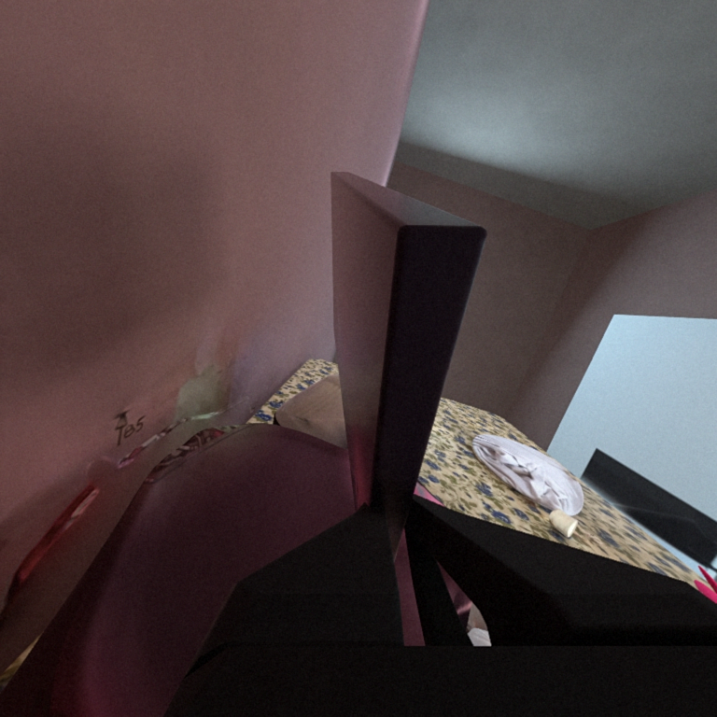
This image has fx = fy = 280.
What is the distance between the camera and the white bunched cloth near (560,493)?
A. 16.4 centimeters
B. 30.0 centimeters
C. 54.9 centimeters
C
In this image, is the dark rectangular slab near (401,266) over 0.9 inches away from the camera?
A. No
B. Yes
B
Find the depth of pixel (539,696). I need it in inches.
0.8 inches.
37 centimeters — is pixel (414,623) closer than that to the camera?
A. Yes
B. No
A
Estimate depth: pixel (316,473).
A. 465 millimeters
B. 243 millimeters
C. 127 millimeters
B
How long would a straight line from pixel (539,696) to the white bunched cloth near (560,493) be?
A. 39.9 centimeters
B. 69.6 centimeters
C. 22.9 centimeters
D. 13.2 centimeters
B
